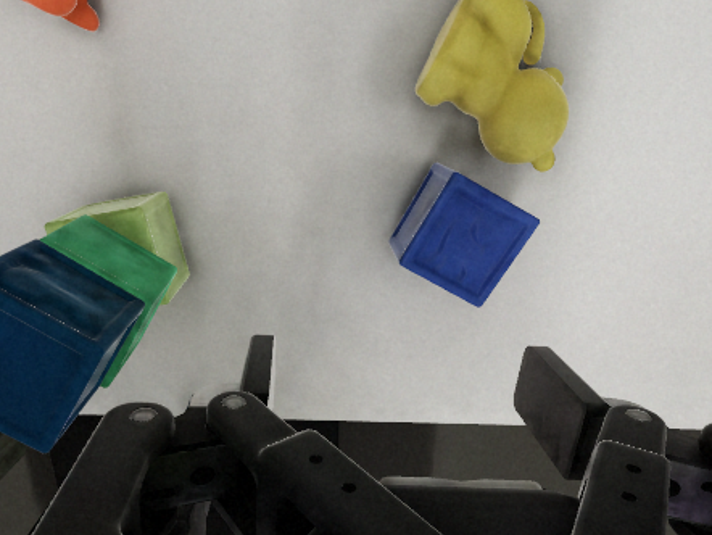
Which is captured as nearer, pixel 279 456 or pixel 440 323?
pixel 279 456

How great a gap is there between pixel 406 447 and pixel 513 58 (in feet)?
3.070

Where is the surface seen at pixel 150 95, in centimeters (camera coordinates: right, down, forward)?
(-11.8, -9.6, 31.1)

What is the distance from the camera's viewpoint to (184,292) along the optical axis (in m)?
0.343

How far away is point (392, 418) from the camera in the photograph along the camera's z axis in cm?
37.8

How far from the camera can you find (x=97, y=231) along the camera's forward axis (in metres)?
0.264

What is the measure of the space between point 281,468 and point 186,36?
282mm

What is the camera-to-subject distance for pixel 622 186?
0.344m

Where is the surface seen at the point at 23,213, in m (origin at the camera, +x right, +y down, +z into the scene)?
(-0.208, -0.033, 0.322)

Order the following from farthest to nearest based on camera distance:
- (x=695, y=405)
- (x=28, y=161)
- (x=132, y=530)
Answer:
(x=695, y=405) > (x=28, y=161) > (x=132, y=530)

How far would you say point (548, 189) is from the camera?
0.342 metres

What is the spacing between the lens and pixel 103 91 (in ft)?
1.012

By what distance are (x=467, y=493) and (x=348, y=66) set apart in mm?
269

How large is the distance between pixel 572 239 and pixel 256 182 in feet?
0.649

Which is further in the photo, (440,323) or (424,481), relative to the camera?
(440,323)

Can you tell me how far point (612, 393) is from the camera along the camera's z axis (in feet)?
1.259

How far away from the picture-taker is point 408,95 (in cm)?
32.2
